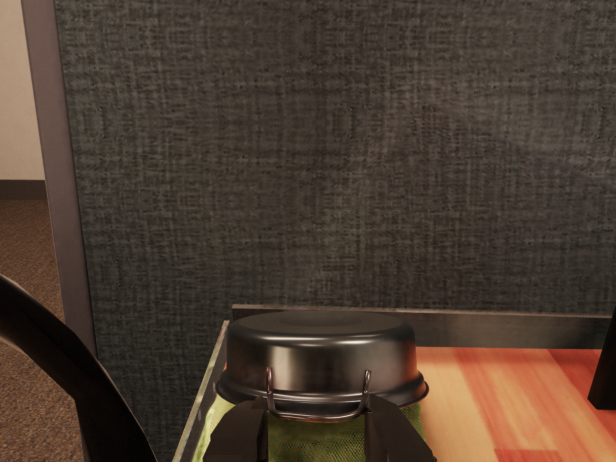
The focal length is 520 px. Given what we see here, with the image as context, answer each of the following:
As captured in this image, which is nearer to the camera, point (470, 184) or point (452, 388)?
point (452, 388)

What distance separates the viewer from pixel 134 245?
344 millimetres

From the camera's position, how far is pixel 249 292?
35.3 centimetres

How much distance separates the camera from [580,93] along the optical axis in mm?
317

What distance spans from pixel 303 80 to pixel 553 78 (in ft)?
0.496

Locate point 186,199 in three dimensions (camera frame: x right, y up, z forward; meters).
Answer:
(-0.079, 0.020, 0.335)

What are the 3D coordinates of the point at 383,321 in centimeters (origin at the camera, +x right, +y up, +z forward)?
(3.5, -4.2, 24.3)

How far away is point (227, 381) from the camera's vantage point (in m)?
0.226

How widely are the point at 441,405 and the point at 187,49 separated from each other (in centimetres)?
24.8

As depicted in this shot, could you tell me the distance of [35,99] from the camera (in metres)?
0.316

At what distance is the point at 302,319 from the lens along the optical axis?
246 mm

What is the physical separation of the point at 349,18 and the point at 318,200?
0.365ft

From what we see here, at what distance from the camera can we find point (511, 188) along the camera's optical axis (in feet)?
1.093

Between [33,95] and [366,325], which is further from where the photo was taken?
[33,95]

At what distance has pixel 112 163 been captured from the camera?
0.329m

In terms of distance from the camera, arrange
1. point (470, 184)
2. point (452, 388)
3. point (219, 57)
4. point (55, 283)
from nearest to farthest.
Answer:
point (452, 388)
point (219, 57)
point (470, 184)
point (55, 283)

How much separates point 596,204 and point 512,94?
0.092 m
